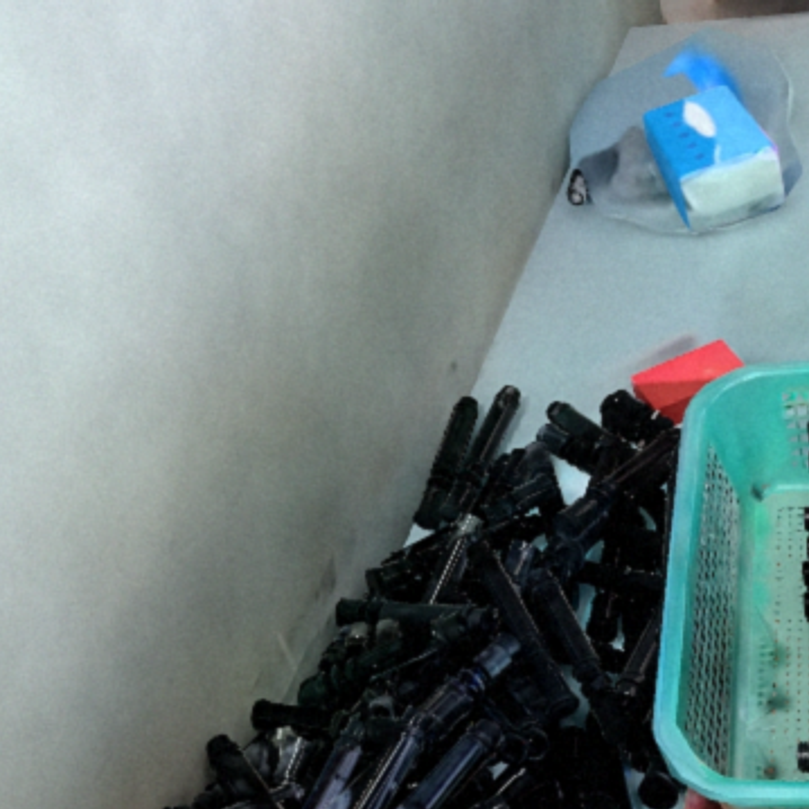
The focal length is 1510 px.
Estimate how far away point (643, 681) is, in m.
1.003
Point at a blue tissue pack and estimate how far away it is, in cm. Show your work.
Location: (710, 172)
Opposite edges: (662, 175), (770, 138)
Size in pixels = sqrt((770 - 662)^2 + (175 - 138)^2) = 114 px
Actual size ≈ 10.8 cm
Depth = focal length * actual size / size in pixels = 1510 * 10.8 / 114 = 143.1 cm
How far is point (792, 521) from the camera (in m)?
1.154
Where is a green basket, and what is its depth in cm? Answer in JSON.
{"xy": [713, 420], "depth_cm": 113.7}
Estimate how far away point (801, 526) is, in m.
1.148
